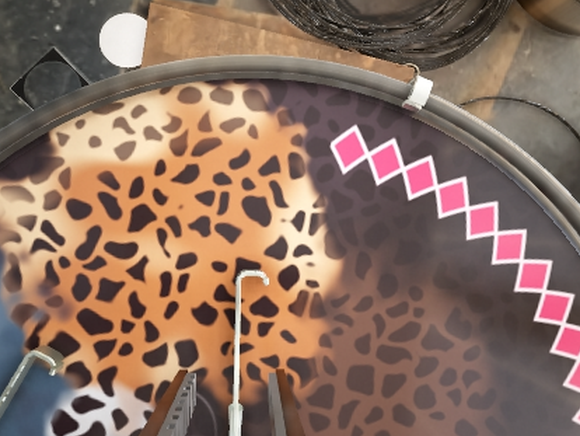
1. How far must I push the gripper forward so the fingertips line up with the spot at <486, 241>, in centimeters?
2.4 cm.
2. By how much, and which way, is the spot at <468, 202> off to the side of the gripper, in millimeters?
Right 116 mm.
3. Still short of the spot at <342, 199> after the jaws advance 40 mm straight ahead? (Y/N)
N.
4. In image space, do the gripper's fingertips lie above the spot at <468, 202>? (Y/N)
N.
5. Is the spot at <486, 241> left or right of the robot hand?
Right.
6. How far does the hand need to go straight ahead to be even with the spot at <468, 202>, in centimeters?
2.3 cm.
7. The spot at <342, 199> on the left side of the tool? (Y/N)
N.
